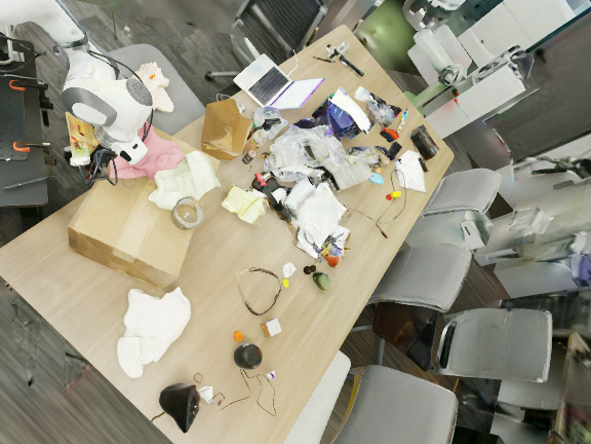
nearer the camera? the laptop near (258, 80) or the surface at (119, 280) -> the surface at (119, 280)
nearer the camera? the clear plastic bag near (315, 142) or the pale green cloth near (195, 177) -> the pale green cloth
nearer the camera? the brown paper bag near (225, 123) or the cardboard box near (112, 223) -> the cardboard box
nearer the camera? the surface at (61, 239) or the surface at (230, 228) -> the surface at (61, 239)
